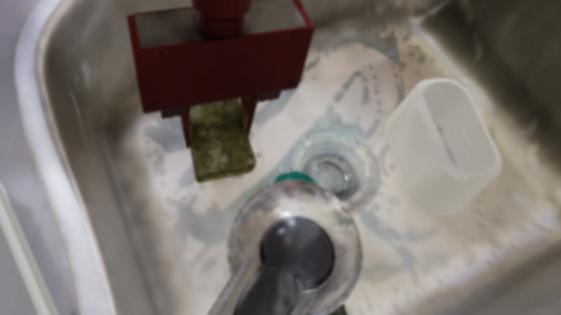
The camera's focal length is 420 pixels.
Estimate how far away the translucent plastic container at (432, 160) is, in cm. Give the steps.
Physical span: about 14.8 cm
Edge pixels: (411, 89), (468, 202)
Span in the image = sqrt((468 - 411)^2 + (202 - 89)^2) = 127 px
Distance = focal length * physical span / span in the image = 420 * 14.8 / 127 = 48.9 cm
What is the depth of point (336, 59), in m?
0.641
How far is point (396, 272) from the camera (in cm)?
49.4
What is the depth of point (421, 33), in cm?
66.7
